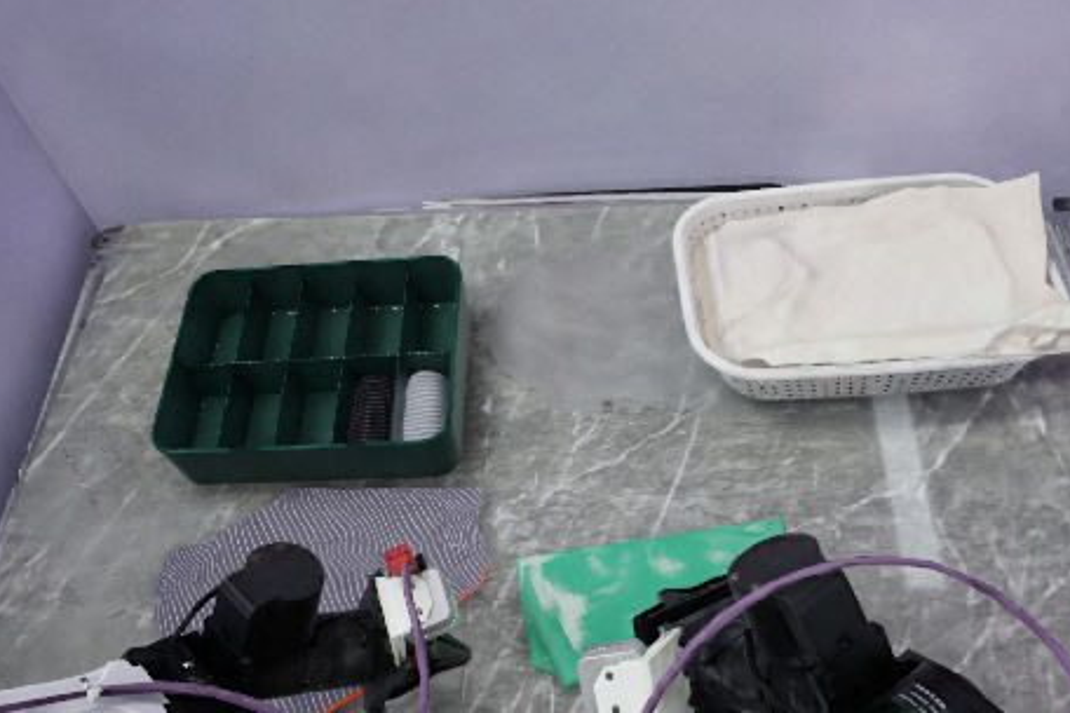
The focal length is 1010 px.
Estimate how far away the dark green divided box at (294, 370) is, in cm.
108.1
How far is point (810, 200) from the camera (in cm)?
109.3
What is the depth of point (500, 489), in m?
1.018
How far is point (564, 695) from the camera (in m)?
0.890
